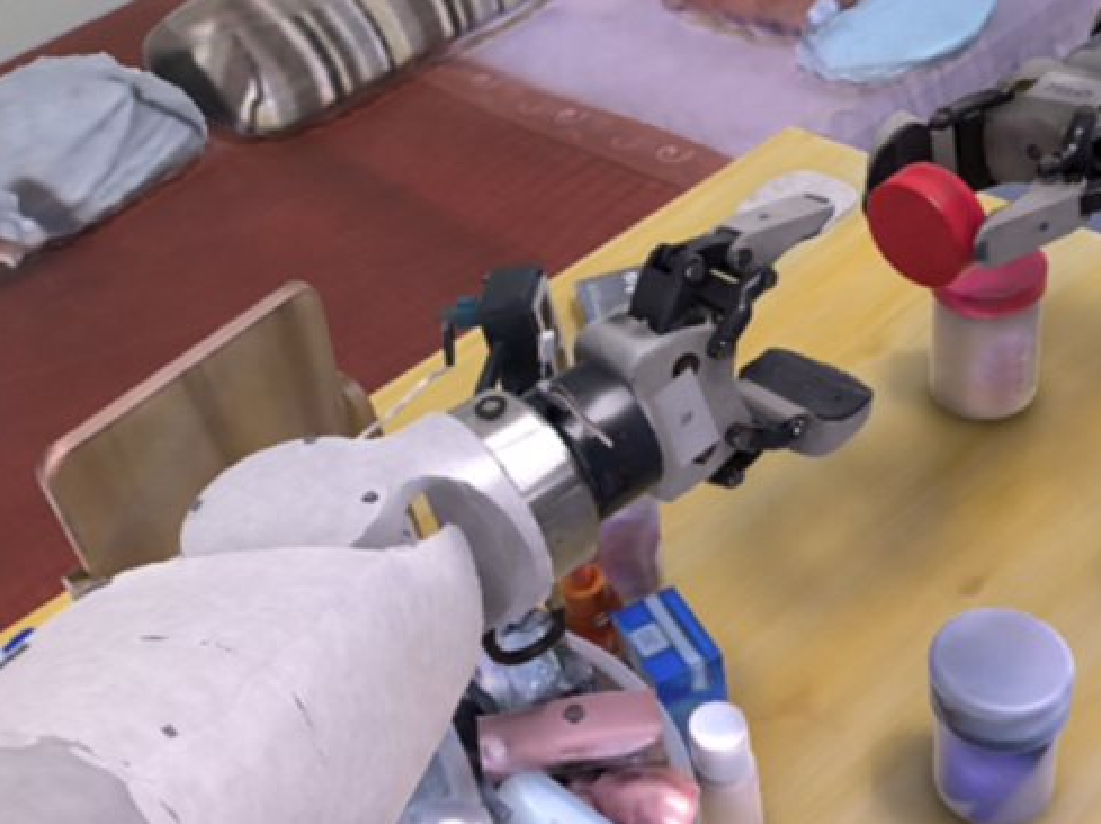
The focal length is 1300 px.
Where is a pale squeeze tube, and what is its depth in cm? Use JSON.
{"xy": [545, 816], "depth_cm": 56.9}
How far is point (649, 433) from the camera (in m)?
0.478
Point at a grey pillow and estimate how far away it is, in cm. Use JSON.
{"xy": [32, 190], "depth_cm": 166.8}
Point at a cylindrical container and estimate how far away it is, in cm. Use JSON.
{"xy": [1003, 795], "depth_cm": 58.9}
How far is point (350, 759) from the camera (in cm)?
32.4
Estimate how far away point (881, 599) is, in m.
0.722
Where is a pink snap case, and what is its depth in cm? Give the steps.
Position in the image: (561, 735)
Endpoints: (480, 746), (661, 721)
Apparent span = √((661 - 480)² + (746 - 721)²) = 183 px
True span ≈ 8.3 cm
Distance from the camera = focal length × true span / apparent span = 1300 × 8.3 / 183 = 59.0 cm
